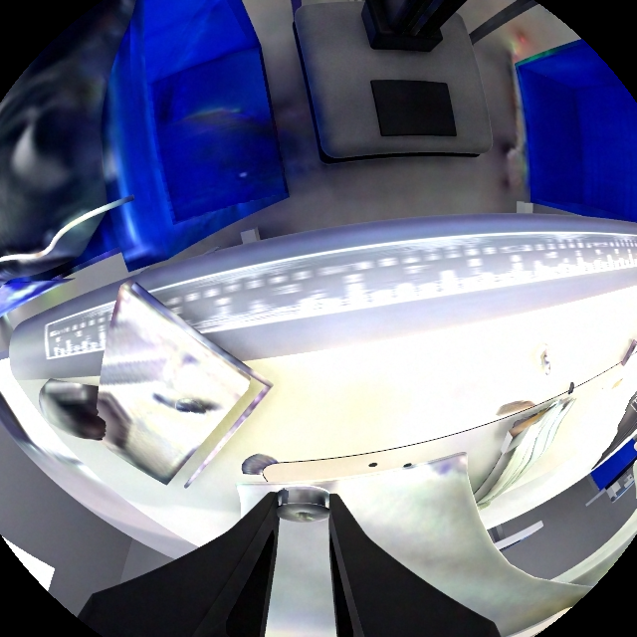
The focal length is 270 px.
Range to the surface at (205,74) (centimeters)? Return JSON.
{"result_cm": 50.7}
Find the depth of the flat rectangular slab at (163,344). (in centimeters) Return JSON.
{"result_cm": 9.0}
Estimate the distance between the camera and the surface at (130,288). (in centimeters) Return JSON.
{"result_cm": 8.2}
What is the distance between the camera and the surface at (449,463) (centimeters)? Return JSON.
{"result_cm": 14.5}
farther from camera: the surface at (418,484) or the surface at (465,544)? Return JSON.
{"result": "surface at (418,484)"}
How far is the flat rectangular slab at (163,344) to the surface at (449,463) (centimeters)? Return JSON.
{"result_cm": 18.0}
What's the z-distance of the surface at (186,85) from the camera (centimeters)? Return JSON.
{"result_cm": 51.5}
